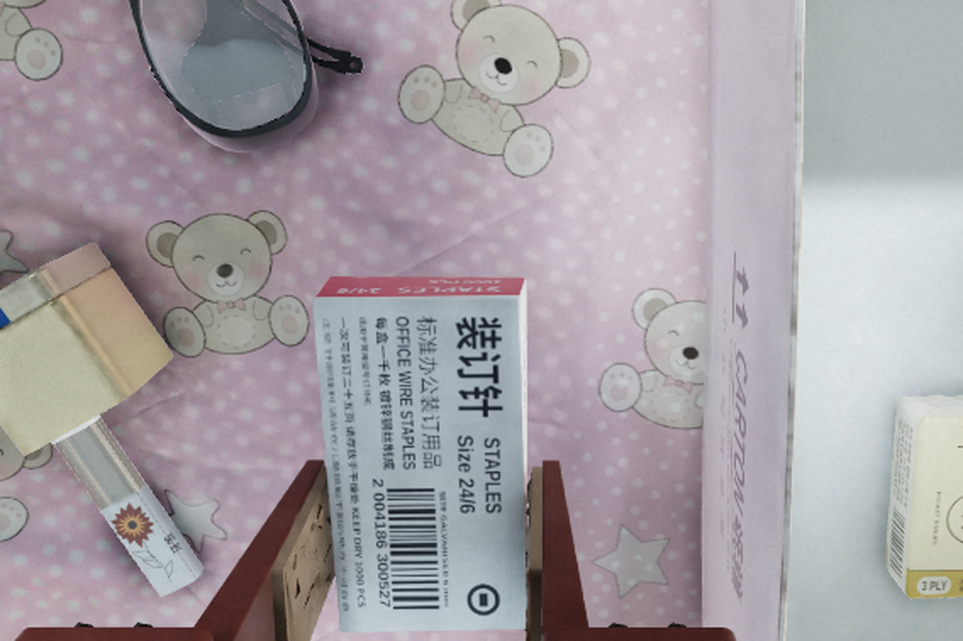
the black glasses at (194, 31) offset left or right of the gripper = left: 93 mm
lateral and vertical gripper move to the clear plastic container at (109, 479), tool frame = left: 146 mm, then down: 73 mm
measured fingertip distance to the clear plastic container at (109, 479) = 231 mm
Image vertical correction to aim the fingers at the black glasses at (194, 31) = up
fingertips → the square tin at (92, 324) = 189 mm
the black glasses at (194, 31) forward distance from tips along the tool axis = 153 mm
